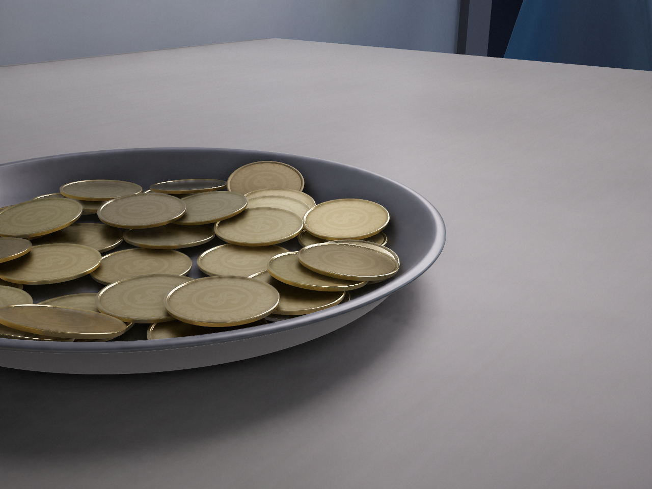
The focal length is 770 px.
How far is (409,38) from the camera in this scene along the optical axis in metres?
1.345

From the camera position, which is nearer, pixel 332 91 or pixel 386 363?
pixel 386 363

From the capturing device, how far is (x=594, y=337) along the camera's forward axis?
8.91 inches

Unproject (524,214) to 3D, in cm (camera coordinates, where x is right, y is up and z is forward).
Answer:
(8.6, 1.3, 33.6)

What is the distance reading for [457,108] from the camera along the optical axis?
1.891 feet

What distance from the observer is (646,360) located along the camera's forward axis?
0.703ft

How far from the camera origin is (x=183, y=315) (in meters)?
0.216

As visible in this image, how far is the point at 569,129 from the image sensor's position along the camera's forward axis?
1.679 ft

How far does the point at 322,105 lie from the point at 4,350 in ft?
1.378

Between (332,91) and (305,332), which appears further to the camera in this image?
(332,91)

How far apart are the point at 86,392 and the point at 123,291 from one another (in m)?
0.048

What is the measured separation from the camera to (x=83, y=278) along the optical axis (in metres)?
0.255

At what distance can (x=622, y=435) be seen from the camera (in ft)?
0.589

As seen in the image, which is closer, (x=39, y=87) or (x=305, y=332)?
(x=305, y=332)

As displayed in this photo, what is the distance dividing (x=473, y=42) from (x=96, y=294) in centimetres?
138.4

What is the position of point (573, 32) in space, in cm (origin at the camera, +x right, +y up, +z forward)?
(60.3, 51.6, 188.3)

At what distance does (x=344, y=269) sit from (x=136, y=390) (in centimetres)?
8.0

